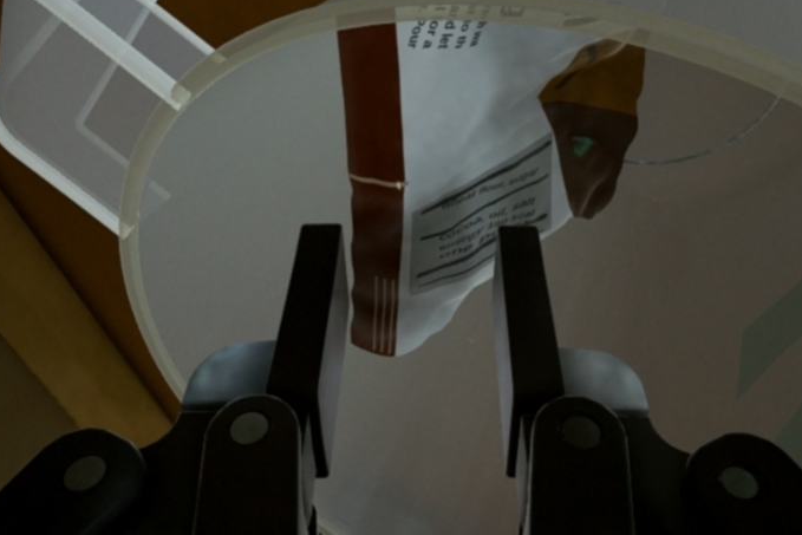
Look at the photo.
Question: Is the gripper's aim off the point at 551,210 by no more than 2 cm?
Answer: no

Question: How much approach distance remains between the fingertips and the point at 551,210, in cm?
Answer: Around 4.9 cm forward.

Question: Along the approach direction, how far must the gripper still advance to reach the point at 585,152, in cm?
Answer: 6.3 cm.

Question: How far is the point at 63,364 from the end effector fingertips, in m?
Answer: Close to 0.332 m.

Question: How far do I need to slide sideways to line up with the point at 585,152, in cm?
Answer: Probably 4.5 cm right.

